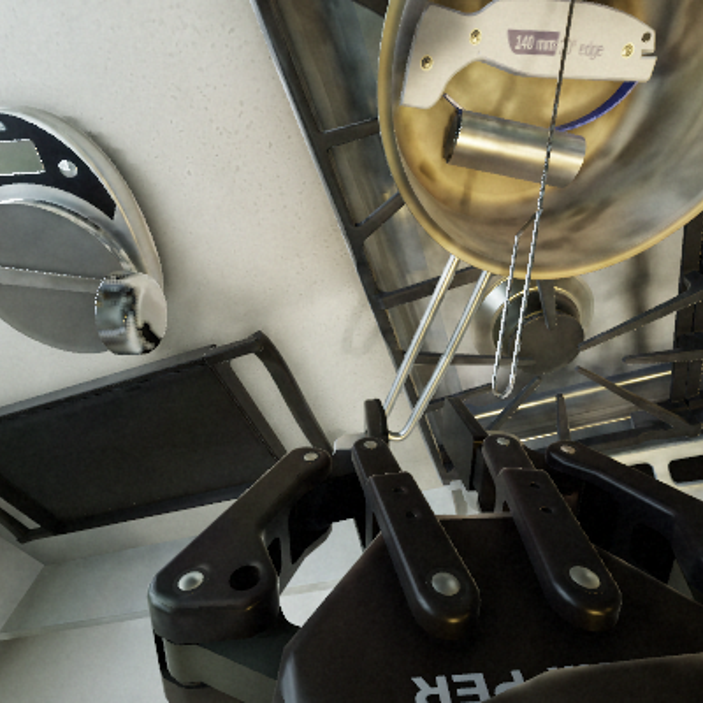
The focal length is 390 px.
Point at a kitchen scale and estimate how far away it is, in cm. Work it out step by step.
Location: (13, 181)
Endpoints: (38, 271), (60, 118)
Size in pixels = √((60 - 38)² + (271 - 118)²) = 155 px
Physical size ≈ 12.2 cm
Depth = focal length · physical size / size in pixels = 390 · 12.2 / 155 = 30.7 cm
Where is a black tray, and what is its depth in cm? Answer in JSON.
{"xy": [79, 461], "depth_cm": 51.1}
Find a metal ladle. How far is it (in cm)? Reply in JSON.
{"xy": [122, 327], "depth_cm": 28.6}
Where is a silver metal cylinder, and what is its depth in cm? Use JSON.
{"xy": [482, 153], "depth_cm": 24.1}
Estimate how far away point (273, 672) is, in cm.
6.7
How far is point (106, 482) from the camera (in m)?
0.535
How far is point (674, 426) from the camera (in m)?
0.411
